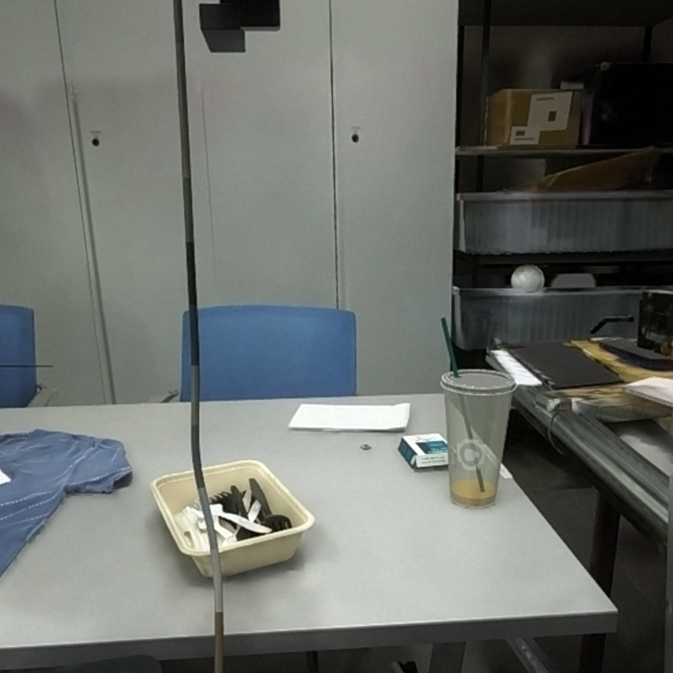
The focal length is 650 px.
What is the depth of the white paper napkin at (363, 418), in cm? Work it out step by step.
True span ≈ 21.5 cm
Opposite edges: (293, 418), (408, 418)
Span in the image = 408 - 293 = 115 px
Distance = focal length · true span / span in the image = 650 · 21.5 / 115 = 121.5 cm
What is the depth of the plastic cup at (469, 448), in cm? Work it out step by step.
True span ≈ 7.1 cm
Opposite edges: (448, 447), (502, 450)
Span in the image = √((502 - 448)² + (450 - 447)²) = 54 px
Distance = focal length · true span / span in the image = 650 · 7.1 / 54 = 85.5 cm
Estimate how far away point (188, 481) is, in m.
0.861
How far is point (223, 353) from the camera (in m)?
1.620
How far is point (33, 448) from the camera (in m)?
1.078
